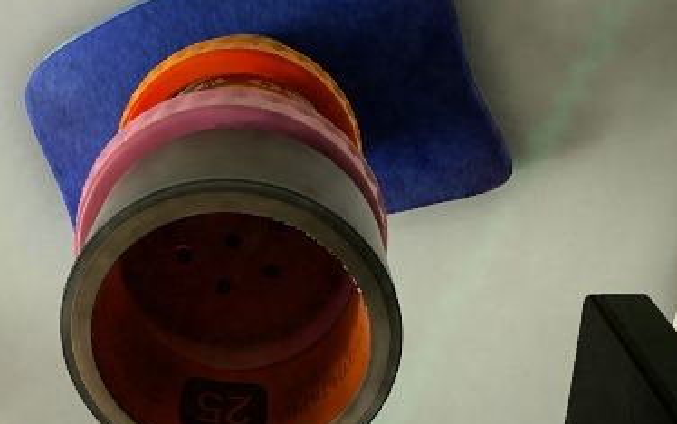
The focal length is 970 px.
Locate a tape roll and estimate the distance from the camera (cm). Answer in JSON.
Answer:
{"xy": [288, 415], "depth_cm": 14.4}

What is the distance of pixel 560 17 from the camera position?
0.26 meters

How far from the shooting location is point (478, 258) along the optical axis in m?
0.28

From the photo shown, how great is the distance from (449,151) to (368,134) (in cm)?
2.1

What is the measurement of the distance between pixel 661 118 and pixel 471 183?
56 mm

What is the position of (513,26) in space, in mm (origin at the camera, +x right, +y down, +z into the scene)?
(45, -48, 257)

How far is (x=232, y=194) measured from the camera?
12.2 centimetres

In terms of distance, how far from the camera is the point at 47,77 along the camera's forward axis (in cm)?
23.8

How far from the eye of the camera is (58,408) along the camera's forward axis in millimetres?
288

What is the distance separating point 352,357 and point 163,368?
0.101 feet

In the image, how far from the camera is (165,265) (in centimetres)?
16.2

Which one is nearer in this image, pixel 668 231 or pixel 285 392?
pixel 285 392

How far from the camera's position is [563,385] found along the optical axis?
29.7 cm

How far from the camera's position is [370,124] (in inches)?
9.74

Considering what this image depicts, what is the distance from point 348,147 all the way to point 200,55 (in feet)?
0.16

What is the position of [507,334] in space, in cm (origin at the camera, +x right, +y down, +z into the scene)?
(5.0, 3.6, 29.0)

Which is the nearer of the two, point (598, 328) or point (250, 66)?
point (598, 328)

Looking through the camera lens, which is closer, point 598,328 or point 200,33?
point 598,328
